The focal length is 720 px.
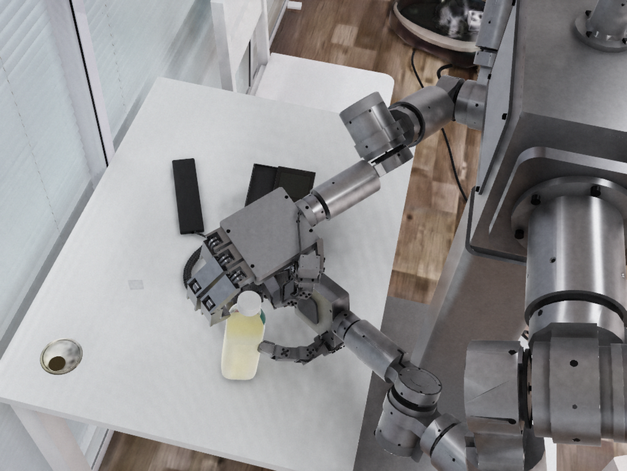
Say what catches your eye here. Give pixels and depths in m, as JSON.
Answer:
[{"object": "yellow drink bottle", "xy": [235, 365], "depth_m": 1.154}, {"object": "telephone handset", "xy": [187, 203], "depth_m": 1.413}]

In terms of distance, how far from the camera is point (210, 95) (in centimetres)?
162.0

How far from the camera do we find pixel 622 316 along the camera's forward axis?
672 mm

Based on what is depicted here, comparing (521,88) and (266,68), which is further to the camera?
(266,68)

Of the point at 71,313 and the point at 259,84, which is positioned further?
the point at 259,84

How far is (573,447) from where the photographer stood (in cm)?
197.2

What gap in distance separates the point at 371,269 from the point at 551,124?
2.202ft

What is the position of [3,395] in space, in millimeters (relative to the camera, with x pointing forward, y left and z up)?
(1159, 498, -258)

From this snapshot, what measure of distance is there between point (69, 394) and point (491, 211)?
0.74 meters

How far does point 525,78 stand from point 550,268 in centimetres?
20.6

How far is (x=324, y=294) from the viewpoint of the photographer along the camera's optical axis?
41.86 inches

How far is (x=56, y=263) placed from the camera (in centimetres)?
132.0

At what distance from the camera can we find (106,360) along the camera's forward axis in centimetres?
120.9

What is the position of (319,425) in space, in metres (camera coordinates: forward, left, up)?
(1.162, -0.010, -0.307)

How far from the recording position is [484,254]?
3.432 feet

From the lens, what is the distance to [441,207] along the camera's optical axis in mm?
2470

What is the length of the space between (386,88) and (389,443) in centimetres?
138.9

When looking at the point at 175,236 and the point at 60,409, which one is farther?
the point at 175,236
